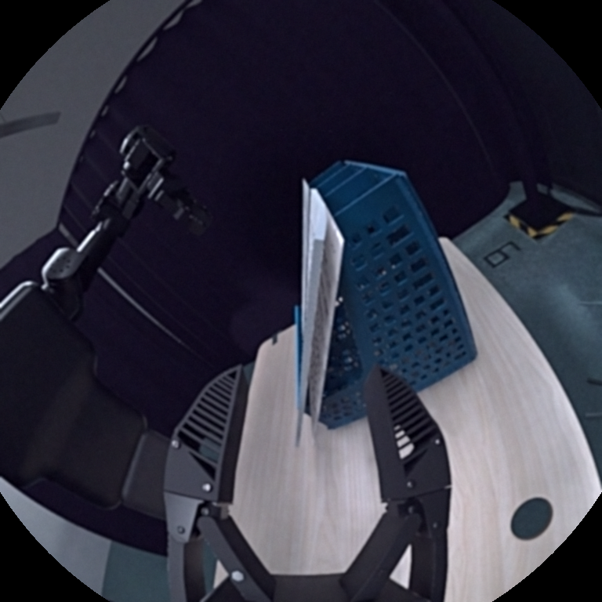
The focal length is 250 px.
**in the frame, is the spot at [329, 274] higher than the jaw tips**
Yes.

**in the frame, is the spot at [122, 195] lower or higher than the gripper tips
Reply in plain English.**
The spot at [122, 195] is higher in the frame.

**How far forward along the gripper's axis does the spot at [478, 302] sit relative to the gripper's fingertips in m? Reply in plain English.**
For the fingertips to be even with the spot at [478, 302], the arm must advance 0.169 m.

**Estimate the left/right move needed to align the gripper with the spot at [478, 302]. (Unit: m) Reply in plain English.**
Measured left/right from the fingertips, the spot at [478, 302] sits 0.286 m to the right.

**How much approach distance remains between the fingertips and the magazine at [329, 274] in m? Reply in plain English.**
The along-axis distance from the fingertips to the magazine works out to 0.066 m.

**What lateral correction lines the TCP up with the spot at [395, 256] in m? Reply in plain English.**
The left-right offset of the spot at [395, 256] with respect to the end effector is 0.114 m to the right.

